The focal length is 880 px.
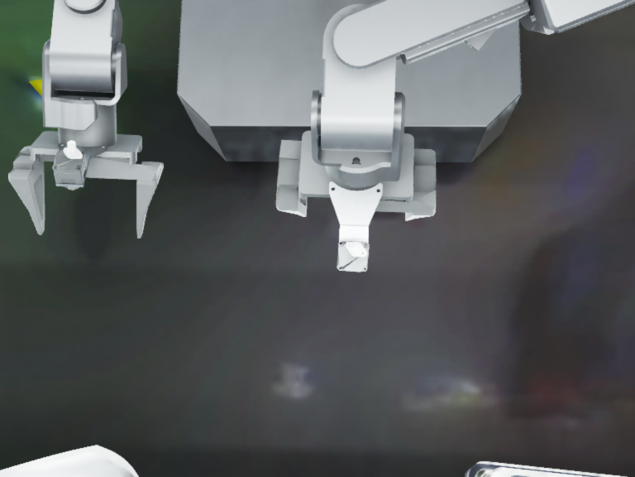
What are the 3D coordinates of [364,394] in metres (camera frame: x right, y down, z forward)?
(0.089, 0.296, 1.672)

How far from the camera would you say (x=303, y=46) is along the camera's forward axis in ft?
5.146

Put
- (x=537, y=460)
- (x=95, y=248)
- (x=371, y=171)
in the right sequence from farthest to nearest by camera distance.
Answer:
(x=95, y=248), (x=537, y=460), (x=371, y=171)

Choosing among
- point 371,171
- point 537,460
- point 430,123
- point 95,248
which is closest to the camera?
point 371,171

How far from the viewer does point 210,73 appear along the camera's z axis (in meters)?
1.565

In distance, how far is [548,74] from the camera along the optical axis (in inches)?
70.53

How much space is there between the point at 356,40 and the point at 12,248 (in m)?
1.275

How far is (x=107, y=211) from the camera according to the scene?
5.805 feet

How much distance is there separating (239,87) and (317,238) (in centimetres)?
35.2

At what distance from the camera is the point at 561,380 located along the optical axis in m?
1.663

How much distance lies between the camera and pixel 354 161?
0.742 m

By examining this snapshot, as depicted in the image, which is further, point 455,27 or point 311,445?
point 311,445

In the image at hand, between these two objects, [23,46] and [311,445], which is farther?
[23,46]

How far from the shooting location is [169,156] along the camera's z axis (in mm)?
1789

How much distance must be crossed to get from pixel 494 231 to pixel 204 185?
0.584 m

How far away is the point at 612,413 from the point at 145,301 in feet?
3.004

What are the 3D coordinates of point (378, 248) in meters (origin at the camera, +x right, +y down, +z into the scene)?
(0.119, 0.019, 1.731)

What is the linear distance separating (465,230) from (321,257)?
289 mm

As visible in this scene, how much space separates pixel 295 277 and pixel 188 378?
0.282 metres

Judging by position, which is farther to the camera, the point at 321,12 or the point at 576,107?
the point at 576,107

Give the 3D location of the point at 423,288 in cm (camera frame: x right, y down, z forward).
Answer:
(20.6, 9.7, 171.0)

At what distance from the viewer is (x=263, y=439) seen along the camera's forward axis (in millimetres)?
1663

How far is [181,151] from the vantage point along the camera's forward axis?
5.870 ft
